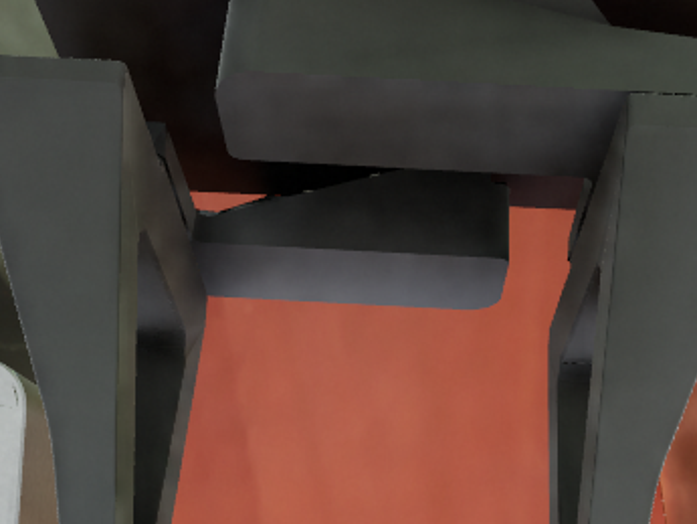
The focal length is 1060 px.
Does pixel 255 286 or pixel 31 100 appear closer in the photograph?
pixel 31 100

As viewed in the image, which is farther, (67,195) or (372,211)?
(372,211)

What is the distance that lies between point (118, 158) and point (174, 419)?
1.88 inches

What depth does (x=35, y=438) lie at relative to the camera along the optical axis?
975 mm

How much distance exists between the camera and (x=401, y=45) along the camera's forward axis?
13.7 cm

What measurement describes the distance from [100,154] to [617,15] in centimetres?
7.4

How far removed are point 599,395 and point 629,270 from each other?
1.5 centimetres

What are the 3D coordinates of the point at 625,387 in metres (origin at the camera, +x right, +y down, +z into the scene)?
(0.033, 0.015, 0.124)

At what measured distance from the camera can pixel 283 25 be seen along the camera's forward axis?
0.137 m

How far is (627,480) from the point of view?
123mm

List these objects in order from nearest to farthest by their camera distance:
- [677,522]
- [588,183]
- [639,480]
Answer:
[639,480]
[588,183]
[677,522]

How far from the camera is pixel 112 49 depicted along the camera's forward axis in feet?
0.543

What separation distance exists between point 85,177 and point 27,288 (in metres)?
0.015

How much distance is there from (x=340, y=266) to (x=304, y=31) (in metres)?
0.051

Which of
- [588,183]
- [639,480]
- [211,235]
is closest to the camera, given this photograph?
[639,480]

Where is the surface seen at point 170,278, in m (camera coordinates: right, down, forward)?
(-0.026, 0.002, 0.157)

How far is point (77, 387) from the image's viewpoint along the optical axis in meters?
0.125

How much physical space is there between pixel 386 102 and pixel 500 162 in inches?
0.79

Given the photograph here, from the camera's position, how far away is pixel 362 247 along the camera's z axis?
17.2 centimetres

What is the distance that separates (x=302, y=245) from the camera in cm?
17.3

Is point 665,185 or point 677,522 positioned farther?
point 677,522

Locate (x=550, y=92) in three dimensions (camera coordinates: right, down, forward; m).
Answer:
(0.025, -0.021, 0.132)

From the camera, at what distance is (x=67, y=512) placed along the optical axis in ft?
0.405
